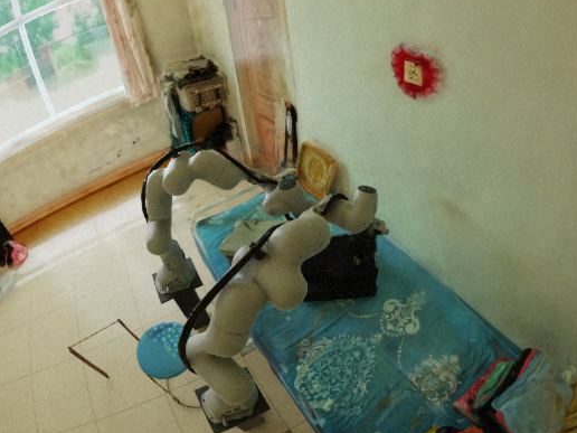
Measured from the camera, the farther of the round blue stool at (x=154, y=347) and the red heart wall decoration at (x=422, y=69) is the round blue stool.
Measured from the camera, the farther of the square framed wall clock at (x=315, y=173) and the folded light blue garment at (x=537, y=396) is the square framed wall clock.
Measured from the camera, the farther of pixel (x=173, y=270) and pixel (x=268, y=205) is pixel (x=173, y=270).
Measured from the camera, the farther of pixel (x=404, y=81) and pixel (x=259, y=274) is pixel (x=404, y=81).
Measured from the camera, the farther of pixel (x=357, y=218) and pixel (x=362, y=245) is pixel (x=362, y=245).
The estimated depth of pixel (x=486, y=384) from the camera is 81.7cm.
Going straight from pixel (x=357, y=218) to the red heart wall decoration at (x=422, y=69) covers 58.8cm.
